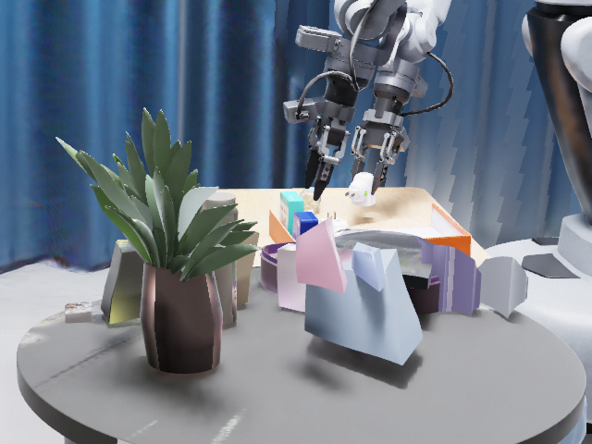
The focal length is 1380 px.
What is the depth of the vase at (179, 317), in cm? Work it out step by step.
Actual size ≈ 10.0 cm
Endpoints: (139, 315), (222, 321)
Size in pixels = sqrt((222 - 139)^2 + (321 - 315)^2) = 83 px
Depth = focal length * actual size / size in pixels = 1380 * 10.0 / 83 = 166.3 cm
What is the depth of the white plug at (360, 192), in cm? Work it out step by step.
Actual size ≈ 6.1 cm
Endpoints: (360, 173), (360, 206)
Size in pixels = 206 - 173 = 33 px
Depth = focal length * actual size / size in pixels = 1380 * 6.1 / 33 = 255.1 cm
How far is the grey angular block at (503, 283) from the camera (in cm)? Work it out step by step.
Actual size ≈ 8.4 cm
Endpoints: (501, 256), (506, 317)
Size in pixels = sqrt((506 - 501)^2 + (317 - 256)^2) = 61 px
Depth = focal length * actual size / size in pixels = 1380 * 8.4 / 61 = 190.0 cm
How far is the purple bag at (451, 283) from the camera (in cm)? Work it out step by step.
Actual size ≈ 9.3 cm
Endpoints: (451, 247), (451, 311)
Size in pixels = 311 - 247 = 64 px
Depth = focal length * actual size / size in pixels = 1380 * 9.3 / 64 = 200.5 cm
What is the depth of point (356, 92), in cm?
208.4
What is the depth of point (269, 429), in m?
1.518
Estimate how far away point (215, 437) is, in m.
1.493
